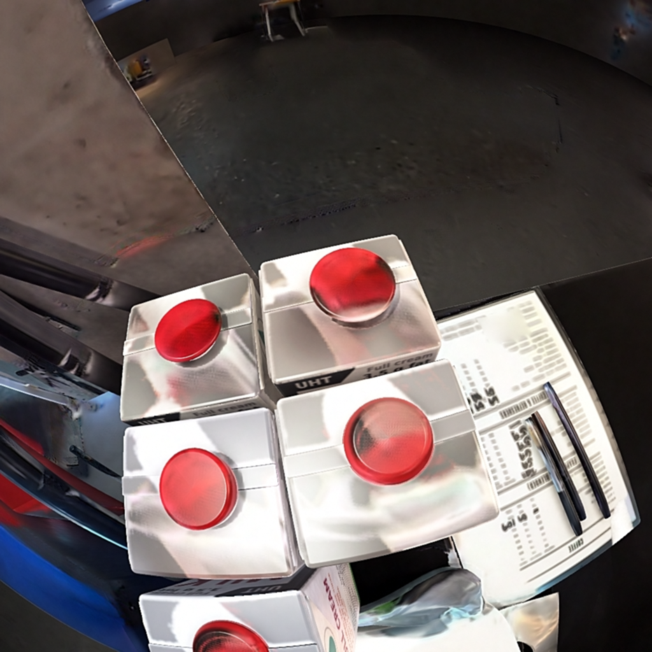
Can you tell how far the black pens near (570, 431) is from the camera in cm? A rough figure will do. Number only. 26
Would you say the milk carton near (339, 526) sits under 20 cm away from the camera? yes
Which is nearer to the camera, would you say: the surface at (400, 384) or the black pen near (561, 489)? surface at (400, 384)
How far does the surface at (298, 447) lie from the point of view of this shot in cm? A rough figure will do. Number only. 12
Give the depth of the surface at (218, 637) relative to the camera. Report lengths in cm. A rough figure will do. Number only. 8
